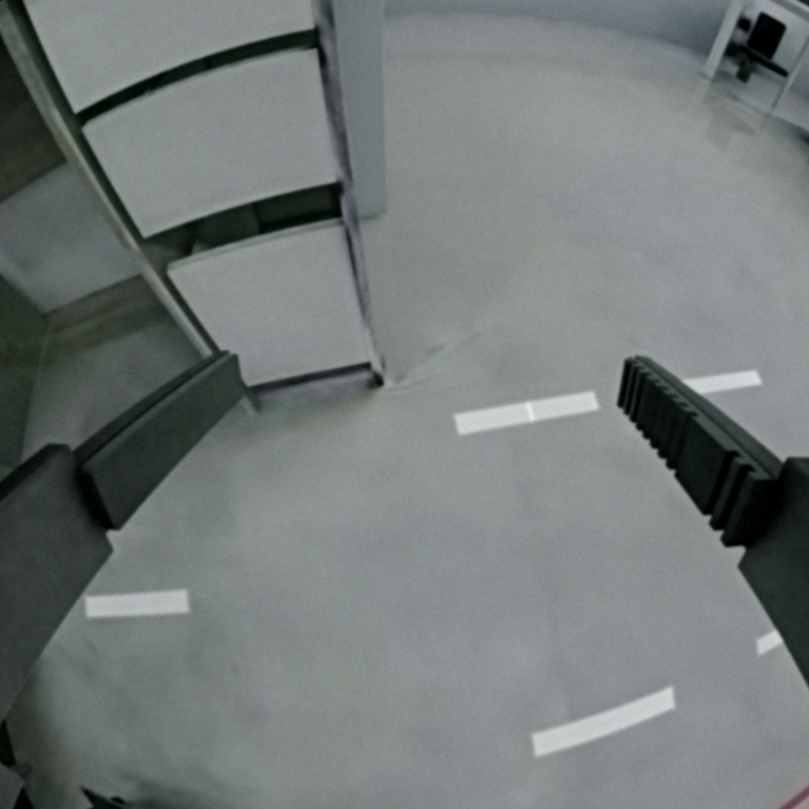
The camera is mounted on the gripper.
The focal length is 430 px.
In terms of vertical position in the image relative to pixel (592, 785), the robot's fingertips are further up.
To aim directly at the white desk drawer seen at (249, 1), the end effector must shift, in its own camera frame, up.
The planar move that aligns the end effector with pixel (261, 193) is 16.2 cm to the left and 7.8 cm up.
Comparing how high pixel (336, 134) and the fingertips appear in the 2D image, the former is higher.
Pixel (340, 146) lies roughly 31.8 cm from the fingertips.
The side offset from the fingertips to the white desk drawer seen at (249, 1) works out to 12.6 cm to the left.
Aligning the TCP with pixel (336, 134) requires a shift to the left.
